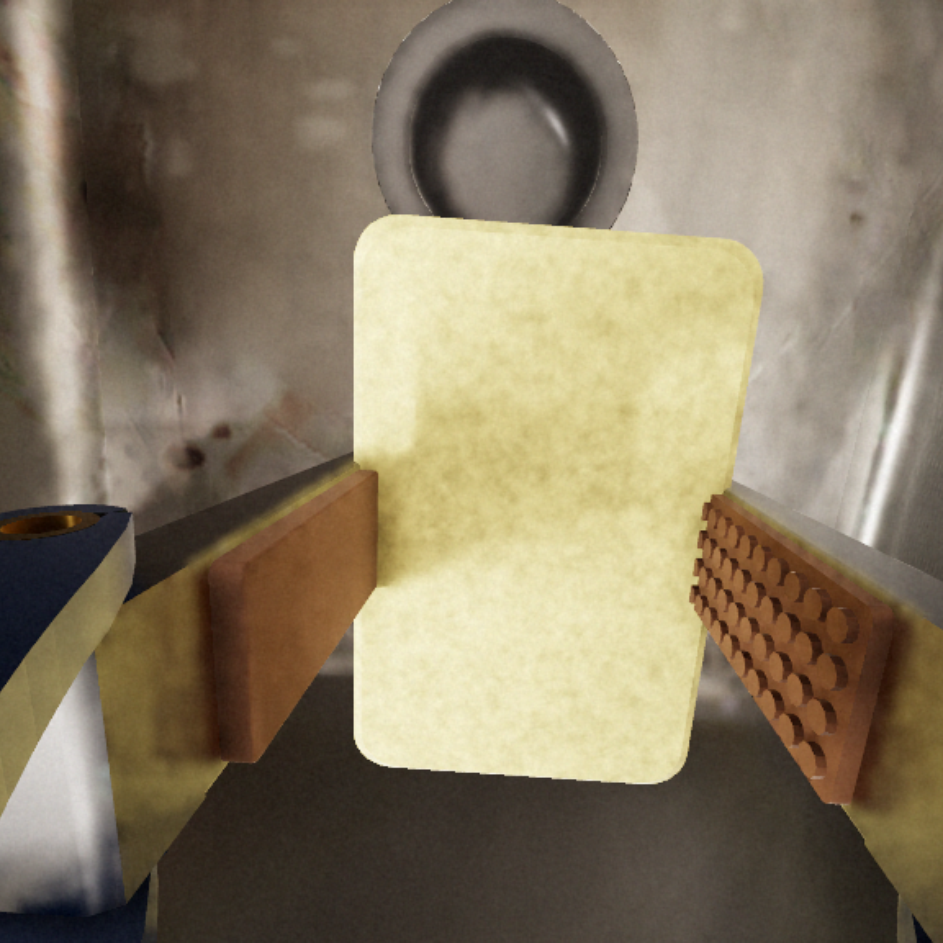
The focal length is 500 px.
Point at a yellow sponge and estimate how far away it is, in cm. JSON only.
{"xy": [524, 527], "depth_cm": 8.2}
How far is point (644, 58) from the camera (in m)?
0.20
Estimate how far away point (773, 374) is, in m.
0.23
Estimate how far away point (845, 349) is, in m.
0.22
